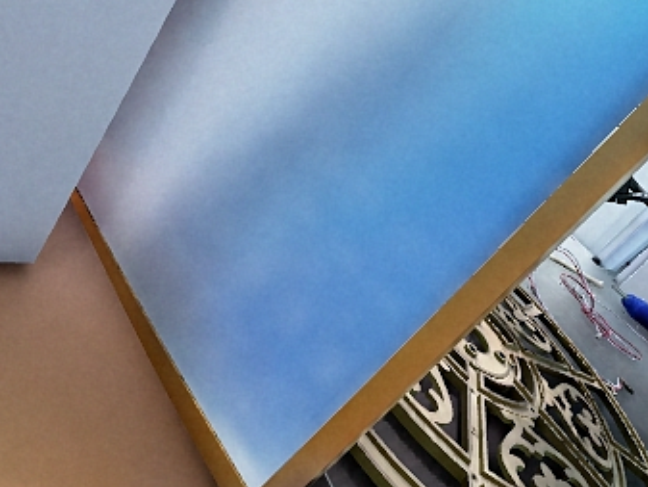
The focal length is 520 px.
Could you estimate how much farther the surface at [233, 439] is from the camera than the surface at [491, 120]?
About 49 mm.

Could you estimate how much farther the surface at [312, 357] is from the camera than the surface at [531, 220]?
About 41 mm.

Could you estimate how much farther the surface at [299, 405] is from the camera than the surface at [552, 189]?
About 43 mm.

